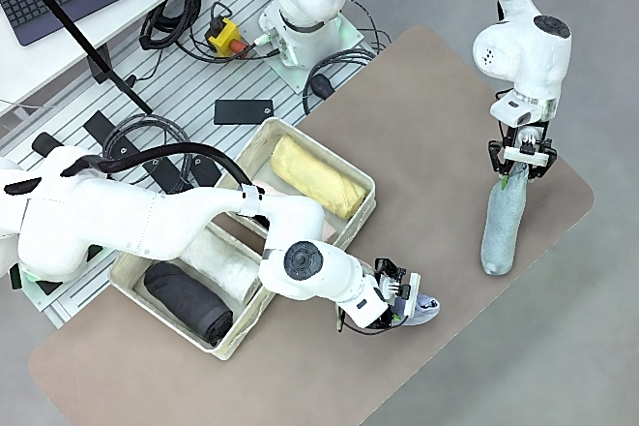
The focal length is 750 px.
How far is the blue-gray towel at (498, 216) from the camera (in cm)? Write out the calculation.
Physical size ≈ 7.4 cm
Endpoints: (487, 214), (520, 221)
Apparent size = √((520 - 487)² + (221 - 214)²) = 34 px
Depth = focal length · physical size / apparent size = 750 · 7.4 / 34 = 163.2 cm
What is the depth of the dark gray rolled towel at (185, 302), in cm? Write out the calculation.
Physical size ≈ 8.9 cm
Endpoints: (175, 316), (202, 283)
Apparent size = √((202 - 175)² + (316 - 283)²) = 43 px
Depth = focal length · physical size / apparent size = 750 · 8.9 / 43 = 155.2 cm
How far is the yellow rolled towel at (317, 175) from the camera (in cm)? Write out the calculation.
Physical size ≈ 7.9 cm
Endpoints: (304, 194), (326, 164)
Apparent size = √((326 - 304)² + (194 - 164)²) = 37 px
Depth = focal length · physical size / apparent size = 750 · 7.9 / 37 = 160.1 cm
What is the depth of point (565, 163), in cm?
170.1
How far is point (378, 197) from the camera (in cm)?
169.4
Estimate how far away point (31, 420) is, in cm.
248.5
